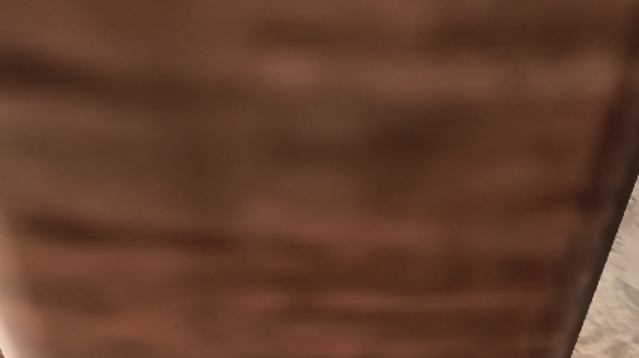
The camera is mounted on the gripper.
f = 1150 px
Question: The spot at (x=379, y=236) and the spot at (x=549, y=270): distance, in centimeters?
Answer: 0.8cm

Question: What's the distance between the spot at (x=473, y=101) and the spot at (x=406, y=187), in centimeters?
Answer: 0.5cm

Question: The spot at (x=568, y=0): more than 2cm from the lens or not?
(A) No (B) Yes
Answer: (B) Yes

Question: What is the direct line distance between the spot at (x=77, y=110) and the spot at (x=475, y=188)?
(A) 3.1cm (B) 1.5cm
Answer: (B) 1.5cm

Question: Along the viewing direction, how far away is the spot at (x=406, y=187)?
(A) 2.6cm (B) 4.3cm
Answer: (B) 4.3cm

Question: How far away from the viewer does the spot at (x=549, y=270) sit?
(A) 3.1cm (B) 7.3cm (C) 4.8cm (D) 11.2cm
Answer: (C) 4.8cm

Question: Please tell me the depth of the spot at (x=77, y=110) as seen from the camera.
(A) 5.7cm (B) 4.0cm
Answer: (B) 4.0cm

Question: please estimate depth for the spot at (x=379, y=236)
(A) 8.8cm (B) 4.6cm
Answer: (B) 4.6cm

